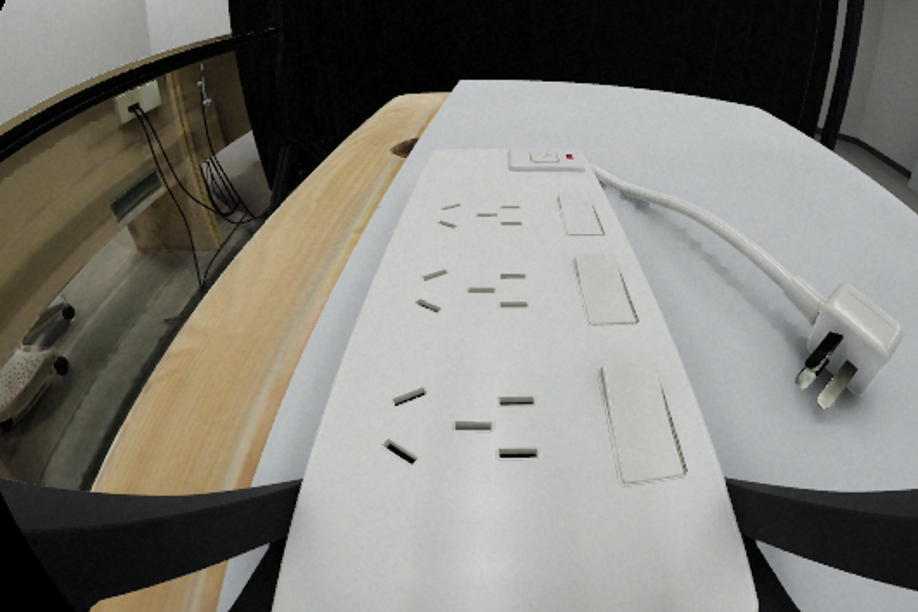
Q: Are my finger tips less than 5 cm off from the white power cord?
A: No.
